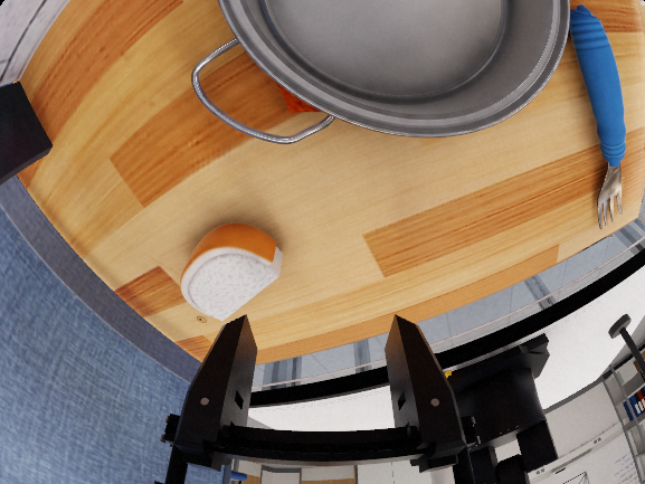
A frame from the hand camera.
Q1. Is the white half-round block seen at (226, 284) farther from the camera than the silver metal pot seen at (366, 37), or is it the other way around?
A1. The white half-round block.

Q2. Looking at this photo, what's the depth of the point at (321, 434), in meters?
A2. 0.070 m.

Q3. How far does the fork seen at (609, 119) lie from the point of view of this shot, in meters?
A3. 0.072 m.

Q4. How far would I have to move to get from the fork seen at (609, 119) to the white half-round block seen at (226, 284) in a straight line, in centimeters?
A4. 20.8 cm.

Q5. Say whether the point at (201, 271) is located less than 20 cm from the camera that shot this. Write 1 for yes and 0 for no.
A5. 1

